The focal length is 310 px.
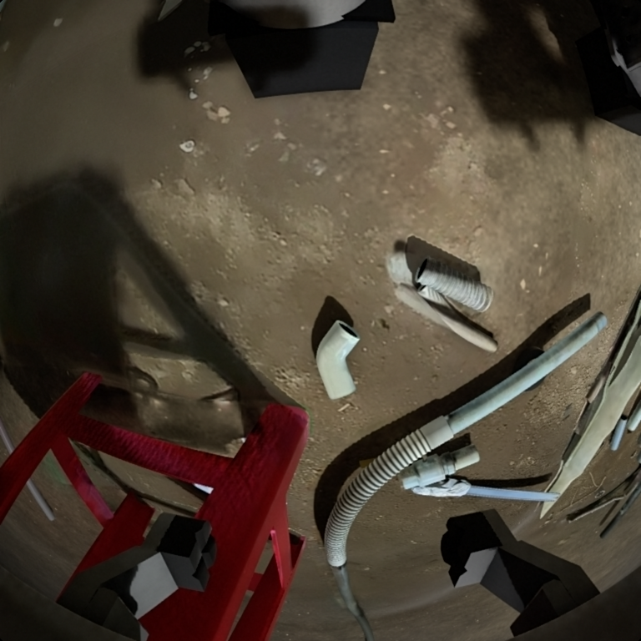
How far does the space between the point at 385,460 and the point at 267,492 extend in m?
0.175

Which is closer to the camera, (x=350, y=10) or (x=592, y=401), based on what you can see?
(x=350, y=10)

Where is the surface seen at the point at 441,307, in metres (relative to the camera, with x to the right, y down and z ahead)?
(0.149, -0.016, 0.361)

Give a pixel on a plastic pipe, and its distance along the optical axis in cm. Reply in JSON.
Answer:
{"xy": [533, 373], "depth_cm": 36.3}

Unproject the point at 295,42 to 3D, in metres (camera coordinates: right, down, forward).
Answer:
(-0.024, -0.265, 0.211)

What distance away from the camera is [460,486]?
1.404ft

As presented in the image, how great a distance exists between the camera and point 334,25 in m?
0.190

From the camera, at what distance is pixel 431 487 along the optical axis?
16.93 inches

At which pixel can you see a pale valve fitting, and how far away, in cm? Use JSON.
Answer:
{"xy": [423, 467], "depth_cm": 40.4}

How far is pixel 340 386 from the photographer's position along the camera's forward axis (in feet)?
1.173

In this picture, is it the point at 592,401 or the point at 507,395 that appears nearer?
the point at 507,395

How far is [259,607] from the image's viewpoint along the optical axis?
376 millimetres

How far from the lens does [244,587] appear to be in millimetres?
214

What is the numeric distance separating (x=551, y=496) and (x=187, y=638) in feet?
2.125

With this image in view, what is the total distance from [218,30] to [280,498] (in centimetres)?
48.0

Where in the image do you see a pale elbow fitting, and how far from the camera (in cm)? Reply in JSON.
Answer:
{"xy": [339, 348], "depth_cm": 35.6}

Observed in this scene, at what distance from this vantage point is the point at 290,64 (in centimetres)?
25.6

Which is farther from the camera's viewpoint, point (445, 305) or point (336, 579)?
point (336, 579)

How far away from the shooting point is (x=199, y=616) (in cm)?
15.3

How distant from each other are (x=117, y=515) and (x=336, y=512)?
1.564 ft
